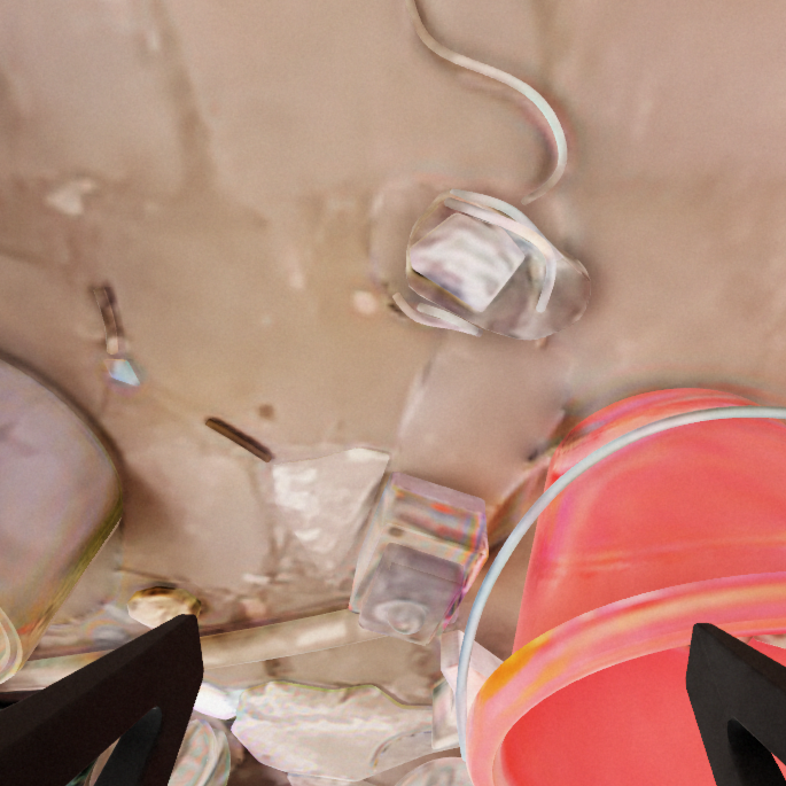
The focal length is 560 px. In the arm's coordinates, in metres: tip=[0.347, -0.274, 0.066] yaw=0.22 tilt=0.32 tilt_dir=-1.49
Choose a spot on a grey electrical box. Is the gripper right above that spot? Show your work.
Grey electrical box: pixel (426, 589)
Spot straight below the gripper: (463, 300)
Error right in the image ≈ -0.012 m
Error up in the image ≈ -0.124 m
Image right, in the arm's axes = (cos(yaw), sin(yaw)) = (cos(0.22), sin(0.22)) = (0.976, 0.218)
Image up, in the arm's axes = (-sin(yaw), cos(yaw)) = (-0.218, 0.976)
Move = error right × image right + error up × image up = -0.012 × (0.976, 0.218) + (-0.124) × (-0.218, 0.976) = (0.015, -0.124) m
Goal = tip + move = (0.347, -0.274) + (0.015, -0.124) = (0.362, -0.398) m
Length of the move = √(0.015² + (-0.124)²) = 0.125 m
Lined up (within 0.02 m)? 0.125 ≥ 0.02, so no
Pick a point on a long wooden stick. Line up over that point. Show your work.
Long wooden stick: pixel (343, 625)
Spot straight below the gripper: (463, 300)
Error right in the image ≈ -0.067 m
Error up in the image ≈ -0.218 m
Image right, in the arm's axes = (cos(yaw), sin(yaw)) = (cos(0.22), sin(0.22)) = (0.976, 0.218)
Image up, in the arm's axes = (-sin(yaw), cos(yaw)) = (-0.218, 0.976)
Move = error right × image right + error up × image up = -0.067 × (0.976, 0.218) + (-0.218) × (-0.218, 0.976) = (-0.018, -0.227) m
Goal = tip + move = (0.347, -0.274) + (-0.018, -0.227) = (0.329, -0.501) m
Length of the move = √((-0.018)² + (-0.227)²) = 0.228 m
Lined up before the move (within 0.02 m)? 0.228 ≥ 0.02, so no
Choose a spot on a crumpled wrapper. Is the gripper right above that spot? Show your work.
Crumpled wrapper: pixel (342, 504)
Spot straight below the gripper: (463, 300)
Error right in the image ≈ -0.062 m
Error up in the image ≈ -0.130 m
Image right, in the arm's axes = (cos(yaw), sin(yaw)) = (cos(0.22), sin(0.22)) = (0.976, 0.218)
Image up, in the arm's axes = (-sin(yaw), cos(yaw)) = (-0.218, 0.976)
Move = error right × image right + error up × image up = -0.062 × (0.976, 0.218) + (-0.130) × (-0.218, 0.976) = (-0.032, -0.140) m
Goal = tip + move = (0.347, -0.274) + (-0.032, -0.140) = (0.315, -0.414) m
Length of the move = √((-0.032)² + (-0.140)²) = 0.144 m
Lined up (within 0.02 m)? 0.144 ≥ 0.02, so no
